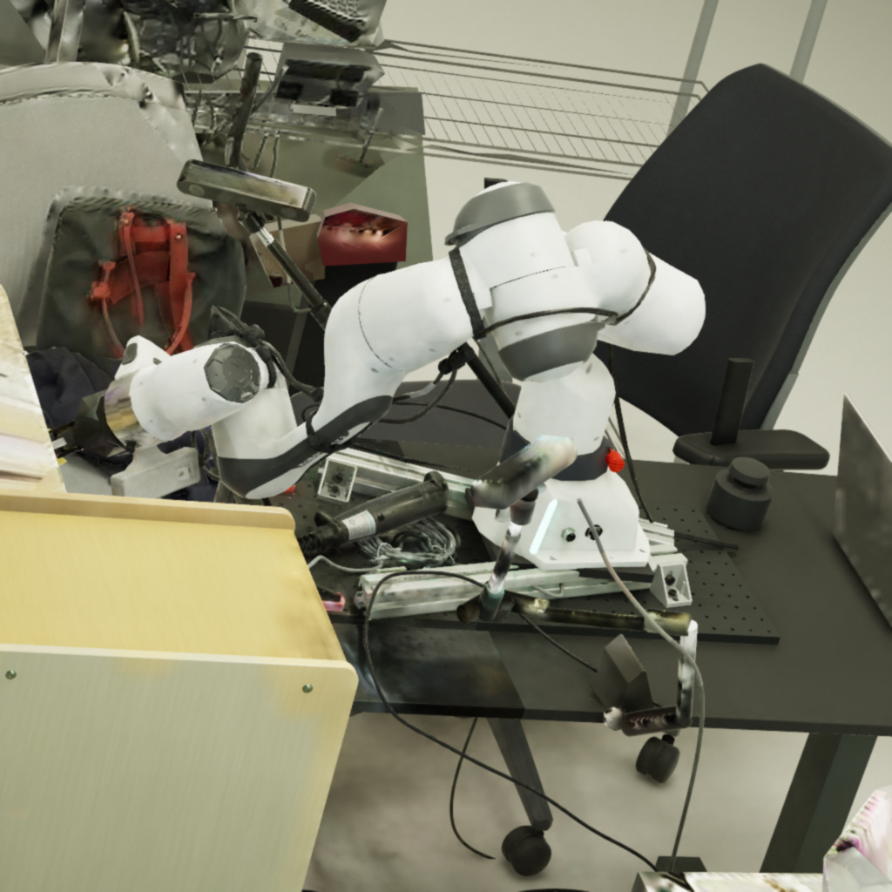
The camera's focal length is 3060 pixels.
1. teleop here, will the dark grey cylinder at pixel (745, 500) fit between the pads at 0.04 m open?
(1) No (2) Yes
1
